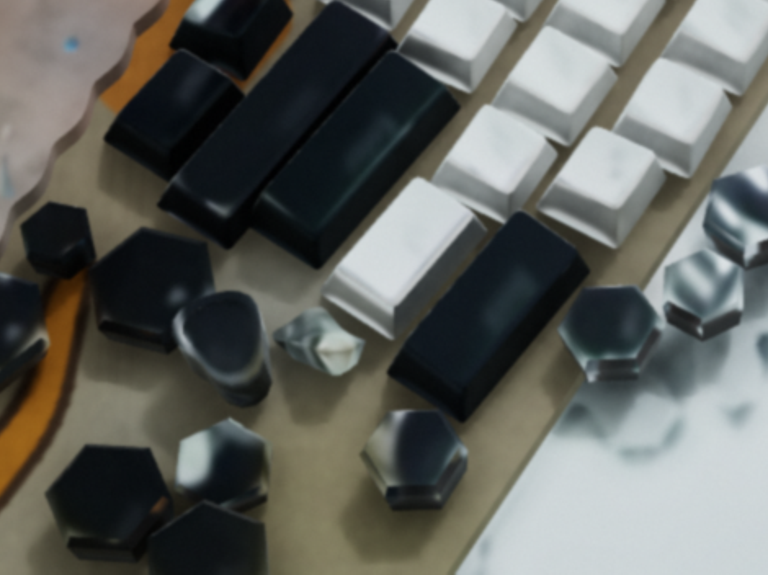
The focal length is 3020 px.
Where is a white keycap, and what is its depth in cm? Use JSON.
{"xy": [672, 108], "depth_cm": 50.9}
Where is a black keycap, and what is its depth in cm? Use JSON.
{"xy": [487, 311], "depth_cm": 49.2}
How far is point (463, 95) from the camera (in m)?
0.53
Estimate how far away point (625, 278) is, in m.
0.51
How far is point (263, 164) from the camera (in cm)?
51.3
